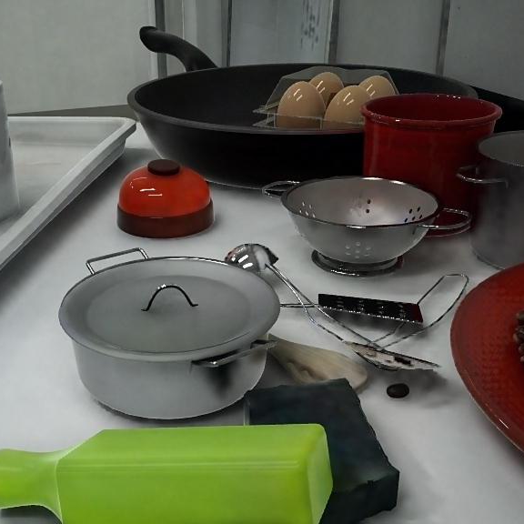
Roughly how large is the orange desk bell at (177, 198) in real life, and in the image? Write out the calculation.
Real span ≈ 6.5 cm
Edge pixels: (119, 198), (211, 198)
Span in the image = 211 - 119 = 92 px
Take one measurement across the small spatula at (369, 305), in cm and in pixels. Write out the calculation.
Real span ≈ 5.4 cm
Edge pixels: (318, 298), (421, 314)
Span in the image = √((421 - 318)² + (314 - 298)²) = 104 px
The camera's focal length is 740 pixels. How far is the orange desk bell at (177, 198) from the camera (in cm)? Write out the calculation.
Depth = focal length · real span / span in the image = 740 · 6.5 / 92 = 52.3 cm
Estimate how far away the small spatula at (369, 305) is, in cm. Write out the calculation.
Depth = focal length · real span / span in the image = 740 · 5.4 / 104 = 38.4 cm
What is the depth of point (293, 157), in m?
0.557
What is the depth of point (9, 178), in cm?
53.6
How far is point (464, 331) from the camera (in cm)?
33.3
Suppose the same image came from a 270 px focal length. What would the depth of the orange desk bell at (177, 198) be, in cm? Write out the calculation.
Depth = focal length · real span / span in the image = 270 · 6.5 / 92 = 19.1 cm
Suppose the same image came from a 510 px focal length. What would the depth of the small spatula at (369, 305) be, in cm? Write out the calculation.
Depth = focal length · real span / span in the image = 510 · 5.4 / 104 = 26.5 cm
